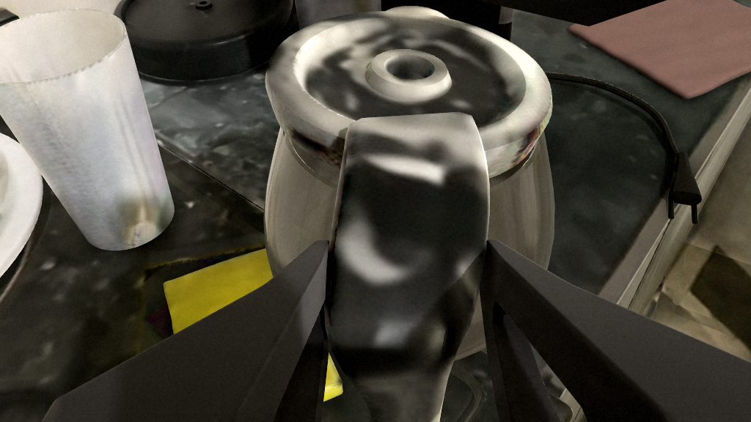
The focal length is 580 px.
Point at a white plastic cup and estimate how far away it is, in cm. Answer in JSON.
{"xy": [108, 122], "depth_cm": 34.6}
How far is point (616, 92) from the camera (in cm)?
50.4
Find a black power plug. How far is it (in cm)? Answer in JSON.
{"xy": [686, 179], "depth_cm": 42.6}
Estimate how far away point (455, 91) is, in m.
0.182
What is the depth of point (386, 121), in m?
0.146
